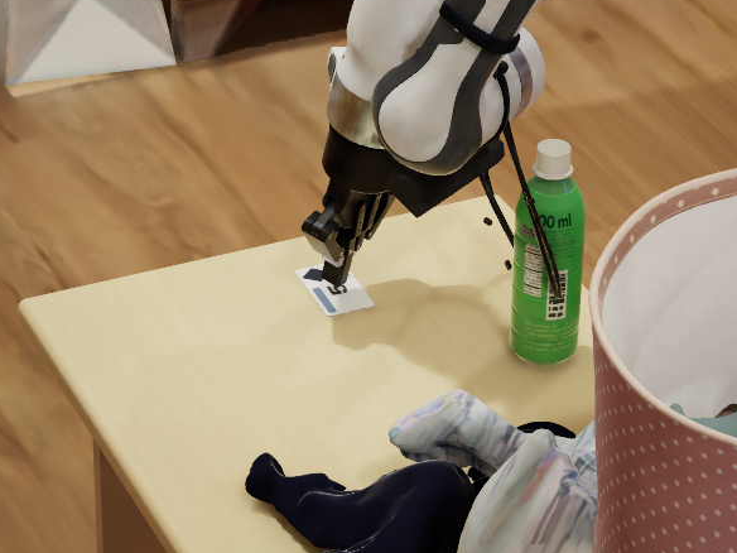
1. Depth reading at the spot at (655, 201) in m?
About 2.16 meters.
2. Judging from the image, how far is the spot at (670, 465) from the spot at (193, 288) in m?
About 0.99 meters.
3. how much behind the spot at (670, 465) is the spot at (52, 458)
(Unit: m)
About 1.45 meters.
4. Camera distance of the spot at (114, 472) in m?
About 2.84 meters.
